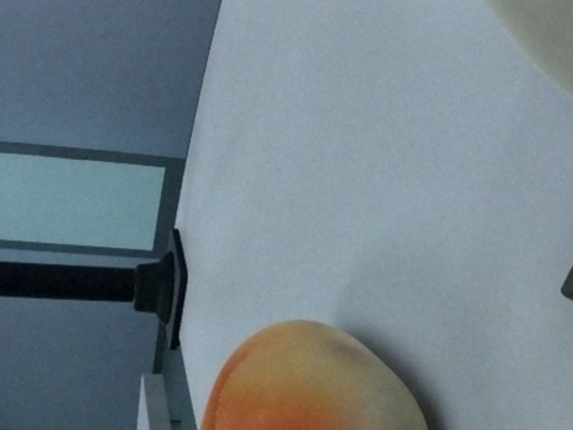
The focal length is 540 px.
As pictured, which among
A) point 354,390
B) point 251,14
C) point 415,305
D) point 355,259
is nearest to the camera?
point 354,390

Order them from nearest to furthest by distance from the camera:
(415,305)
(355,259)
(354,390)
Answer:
(354,390) < (415,305) < (355,259)

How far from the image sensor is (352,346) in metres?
0.12

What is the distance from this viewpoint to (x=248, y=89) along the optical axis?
0.28 m

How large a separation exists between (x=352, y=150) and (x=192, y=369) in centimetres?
23.8

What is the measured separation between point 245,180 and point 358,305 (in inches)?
5.12

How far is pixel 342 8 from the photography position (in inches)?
6.97

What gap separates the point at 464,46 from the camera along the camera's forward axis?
0.371 feet

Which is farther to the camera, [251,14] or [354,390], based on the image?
[251,14]

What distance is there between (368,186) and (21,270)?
320 mm

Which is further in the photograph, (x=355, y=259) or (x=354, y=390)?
(x=355, y=259)

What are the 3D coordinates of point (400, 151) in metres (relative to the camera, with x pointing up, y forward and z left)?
(0.016, 0.135, -0.029)

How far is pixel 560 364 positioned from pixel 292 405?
0.05 meters

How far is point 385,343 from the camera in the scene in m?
0.13

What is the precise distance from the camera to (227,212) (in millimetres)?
292

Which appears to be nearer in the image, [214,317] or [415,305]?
[415,305]

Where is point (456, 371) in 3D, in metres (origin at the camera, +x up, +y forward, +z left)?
(-0.032, 0.105, -0.035)

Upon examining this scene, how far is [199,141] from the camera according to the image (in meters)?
0.39

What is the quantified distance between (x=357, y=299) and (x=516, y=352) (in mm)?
63

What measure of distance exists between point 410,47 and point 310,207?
70 millimetres

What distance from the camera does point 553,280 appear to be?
84 mm

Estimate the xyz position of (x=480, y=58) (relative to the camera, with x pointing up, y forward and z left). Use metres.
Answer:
(0.034, 0.107, -0.041)

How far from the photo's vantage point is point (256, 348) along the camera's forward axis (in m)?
0.13
